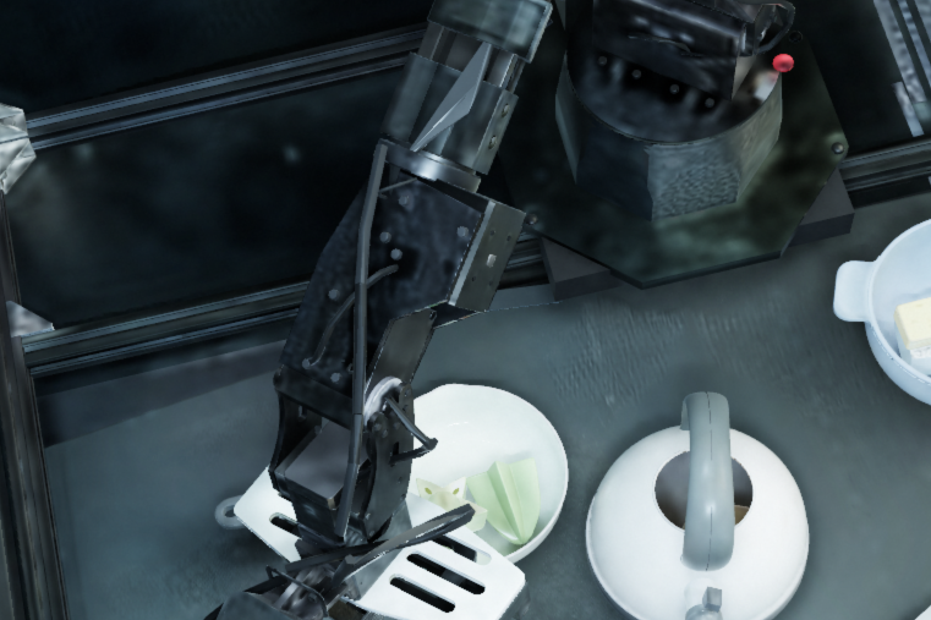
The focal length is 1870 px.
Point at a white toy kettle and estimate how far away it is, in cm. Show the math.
Pixel: (697, 473)
Edges: (624, 452), (772, 618)
Span in pixels = sqrt((772 - 624)**2 + (618 - 452)**2) = 222 px
Physical span ~ 12.5 cm
Depth = focal length * physical span / span in pixels = 1870 * 12.5 / 222 = 105.3 cm
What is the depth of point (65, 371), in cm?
117.3
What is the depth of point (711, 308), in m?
1.142
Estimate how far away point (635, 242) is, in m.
1.119
